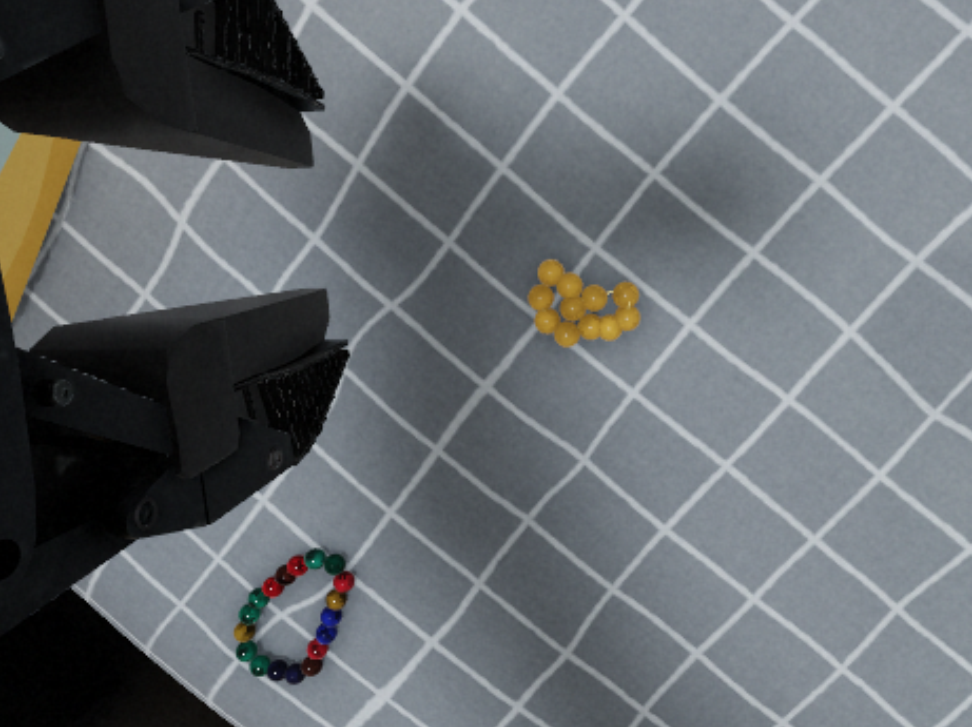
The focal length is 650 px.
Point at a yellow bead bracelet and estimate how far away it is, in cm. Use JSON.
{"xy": [551, 270], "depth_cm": 27.1}
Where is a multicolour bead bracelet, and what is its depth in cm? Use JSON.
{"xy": [258, 669], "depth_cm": 31.4}
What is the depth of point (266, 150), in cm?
15.0
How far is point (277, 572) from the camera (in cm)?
30.8
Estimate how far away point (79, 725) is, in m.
0.65
